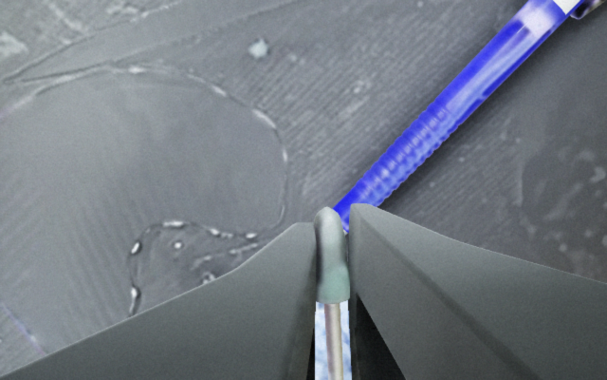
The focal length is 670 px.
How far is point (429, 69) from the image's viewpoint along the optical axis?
14.7 centimetres

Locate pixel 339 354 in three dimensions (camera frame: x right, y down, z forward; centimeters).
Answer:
(0.5, 2.4, 9.9)

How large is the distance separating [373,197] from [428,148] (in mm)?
16

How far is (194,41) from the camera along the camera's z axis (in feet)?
0.470

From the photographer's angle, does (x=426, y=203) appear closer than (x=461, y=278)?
No

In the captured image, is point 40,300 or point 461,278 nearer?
point 461,278

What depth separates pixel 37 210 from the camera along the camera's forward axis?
0.500 ft

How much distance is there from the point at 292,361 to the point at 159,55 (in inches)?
4.52

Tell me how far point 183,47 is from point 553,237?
0.315 feet

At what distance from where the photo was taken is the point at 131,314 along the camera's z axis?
0.527 ft

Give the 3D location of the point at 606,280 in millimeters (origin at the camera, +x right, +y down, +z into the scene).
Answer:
(74, 22, 163)

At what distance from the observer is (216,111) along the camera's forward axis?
0.485 feet

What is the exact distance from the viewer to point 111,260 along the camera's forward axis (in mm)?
156

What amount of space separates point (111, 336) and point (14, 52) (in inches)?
4.66

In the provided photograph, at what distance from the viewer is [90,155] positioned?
5.88 inches

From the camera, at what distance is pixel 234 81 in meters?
0.146
